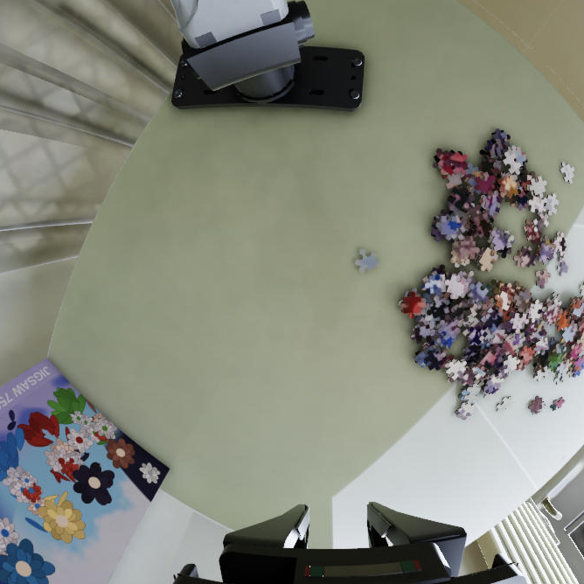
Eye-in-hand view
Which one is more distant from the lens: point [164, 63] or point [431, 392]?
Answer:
Point [164, 63]
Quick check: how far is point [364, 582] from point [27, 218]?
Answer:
Approximately 69.3 cm
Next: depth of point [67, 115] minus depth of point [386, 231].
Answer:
Approximately 11.0 cm
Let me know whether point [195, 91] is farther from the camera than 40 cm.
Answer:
No
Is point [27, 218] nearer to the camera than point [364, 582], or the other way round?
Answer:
Point [364, 582]
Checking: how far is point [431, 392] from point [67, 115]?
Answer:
Approximately 71.8 cm
